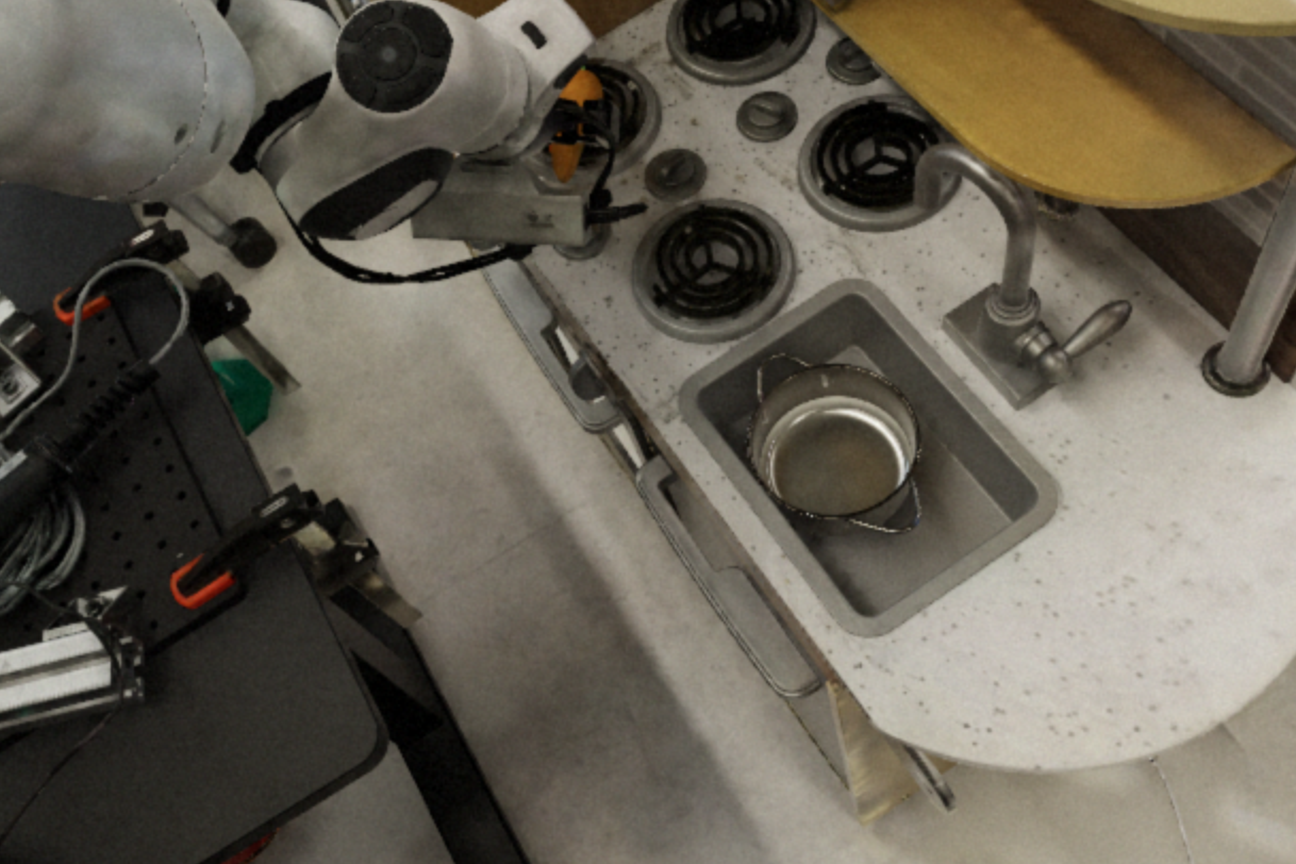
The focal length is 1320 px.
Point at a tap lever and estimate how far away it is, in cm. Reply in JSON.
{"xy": [1052, 362], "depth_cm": 92.4}
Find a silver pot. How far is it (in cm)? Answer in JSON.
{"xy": [828, 430], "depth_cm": 106.0}
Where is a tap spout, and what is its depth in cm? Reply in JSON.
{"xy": [933, 169], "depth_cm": 87.6}
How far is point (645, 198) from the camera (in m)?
1.122
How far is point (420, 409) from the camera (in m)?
1.739
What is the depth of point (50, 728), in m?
0.845
